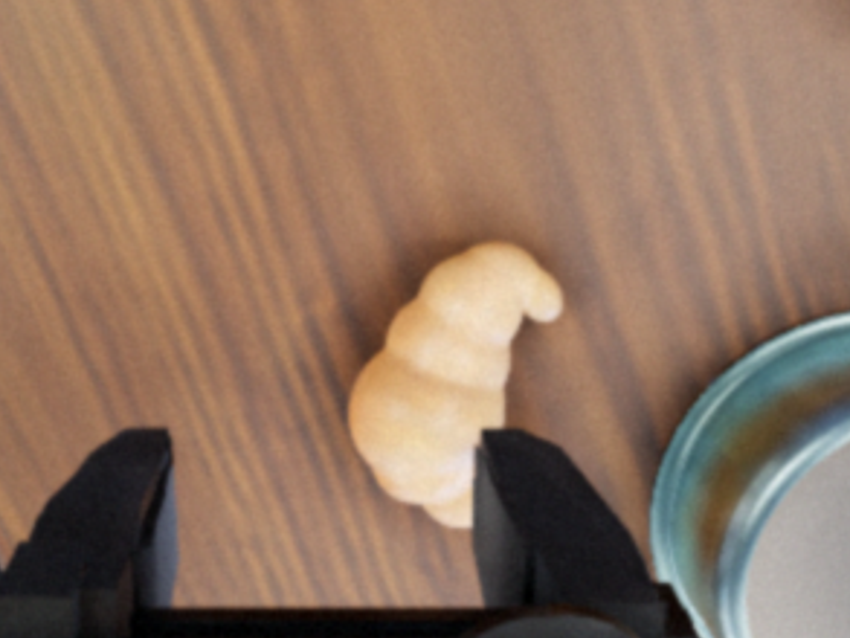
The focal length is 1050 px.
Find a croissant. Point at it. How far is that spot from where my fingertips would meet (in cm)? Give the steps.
Where the fingertips would meet: at (326, 492), depth ≈ 18.1 cm
Croissant: at (439, 427), depth ≈ 21.1 cm
Ahead = object depth - fingertip depth = 21.1 - 18.1 = 3.0 cm
Right of the fingertips ≈ 2.3 cm
Down from the fingertips ≈ -0.5 cm
Total distance = √(ahead² + right² + down²) = √(3.0² + 2.3² + (-0.5)²) = 3.8 cm
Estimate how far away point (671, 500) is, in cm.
24.2
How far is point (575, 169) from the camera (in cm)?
22.6
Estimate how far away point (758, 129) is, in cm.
22.4
